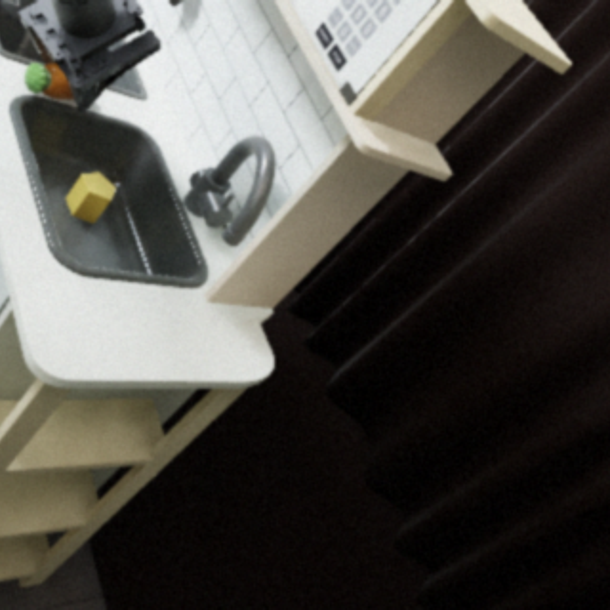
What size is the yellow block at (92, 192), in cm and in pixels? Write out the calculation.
Real size: about 5.4 cm
Endpoints: (74, 217), (104, 177)
Apparent size = sqrt((104 - 74)^2 + (217 - 177)^2) = 50 px
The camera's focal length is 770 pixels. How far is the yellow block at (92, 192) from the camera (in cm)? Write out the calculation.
Distance from the camera = focal length * real size / apparent size = 770 * 5.4 / 50 = 83.2 cm
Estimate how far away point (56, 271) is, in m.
0.69
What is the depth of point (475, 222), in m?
1.55
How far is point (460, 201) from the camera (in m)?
1.53
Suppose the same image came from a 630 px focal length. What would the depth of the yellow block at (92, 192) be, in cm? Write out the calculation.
Distance from the camera = focal length * real size / apparent size = 630 * 5.4 / 50 = 68.0 cm
